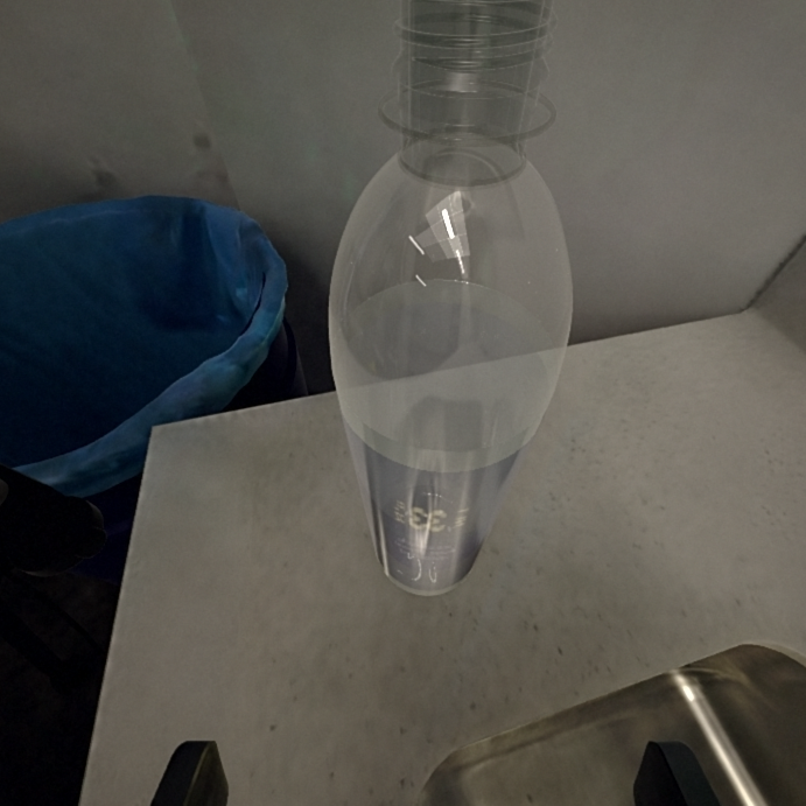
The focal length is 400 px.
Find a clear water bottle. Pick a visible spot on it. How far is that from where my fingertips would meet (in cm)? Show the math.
Where the fingertips would meet: pixel (429, 694), depth ≈ 9.4 cm
Clear water bottle: pixel (475, 224), depth ≈ 7.5 cm
Forward = object depth − fingertip depth = 7.5 − 9.4 = -1.9 cm
Right of the fingertips ≈ 0.8 cm
Down from the fingertips ≈ -10.5 cm
Distance = √(forward² + right² + down²) = √((-1.9)² + 0.8² + (-10.5)²) = 10.7 cm
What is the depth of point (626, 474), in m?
0.317
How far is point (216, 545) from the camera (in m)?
0.281
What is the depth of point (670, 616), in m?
0.254
